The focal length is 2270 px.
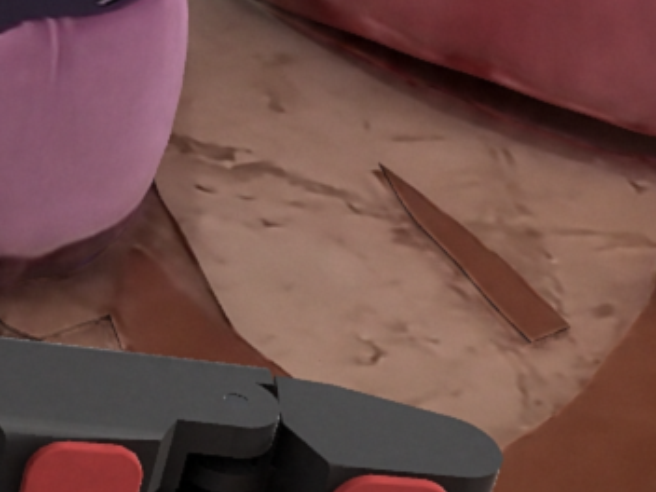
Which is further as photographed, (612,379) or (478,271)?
(478,271)

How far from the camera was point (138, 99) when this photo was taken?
649mm

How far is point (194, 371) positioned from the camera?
53.7 centimetres

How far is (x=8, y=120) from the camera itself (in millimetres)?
607

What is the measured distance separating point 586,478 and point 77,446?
0.160m

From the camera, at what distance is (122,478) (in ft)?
1.675

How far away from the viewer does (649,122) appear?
769 millimetres

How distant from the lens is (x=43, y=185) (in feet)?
2.093

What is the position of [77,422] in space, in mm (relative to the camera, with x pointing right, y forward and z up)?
(-56, 506, -39)

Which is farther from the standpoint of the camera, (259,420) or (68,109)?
(68,109)

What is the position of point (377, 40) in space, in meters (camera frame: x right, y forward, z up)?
(0.018, 0.821, 0.074)

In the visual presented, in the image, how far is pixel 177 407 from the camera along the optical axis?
0.522 m

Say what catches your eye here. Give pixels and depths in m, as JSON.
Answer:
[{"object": "narrow brown scrap", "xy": [530, 319], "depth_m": 0.684}]

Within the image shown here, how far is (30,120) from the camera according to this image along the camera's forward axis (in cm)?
61.3

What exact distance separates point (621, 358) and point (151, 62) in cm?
15.9

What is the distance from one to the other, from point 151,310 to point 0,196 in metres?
0.062

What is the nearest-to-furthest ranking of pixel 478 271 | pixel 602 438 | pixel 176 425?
1. pixel 176 425
2. pixel 602 438
3. pixel 478 271

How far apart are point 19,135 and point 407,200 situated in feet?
0.544
